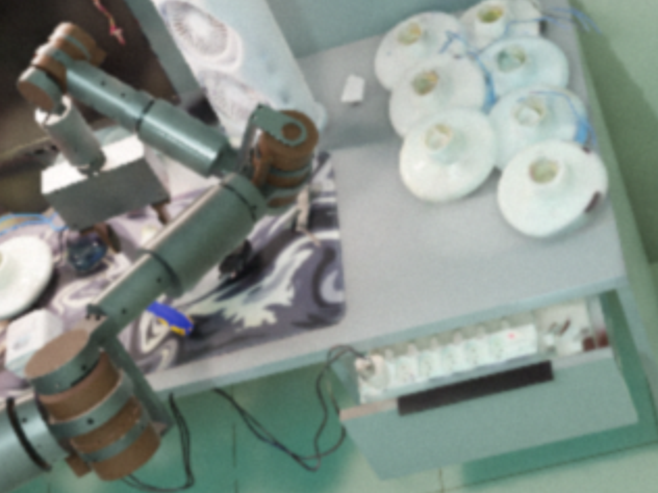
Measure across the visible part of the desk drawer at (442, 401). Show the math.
True size ≈ 35.8 cm
Endpoints: (343, 426), (618, 357)
Size in pixels = √((618 − 343)² + (426 − 357)²) = 284 px
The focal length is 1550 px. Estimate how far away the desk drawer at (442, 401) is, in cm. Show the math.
Distance from the camera = focal length × true size ÷ size in pixels = 1550 × 35.8 ÷ 284 = 195.4 cm
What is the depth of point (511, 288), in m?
1.94
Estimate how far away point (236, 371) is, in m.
2.01
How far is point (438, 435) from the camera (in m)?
2.03
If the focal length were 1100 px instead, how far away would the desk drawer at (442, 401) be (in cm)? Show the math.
Distance from the camera = focal length × true size ÷ size in pixels = 1100 × 35.8 ÷ 284 = 138.7 cm
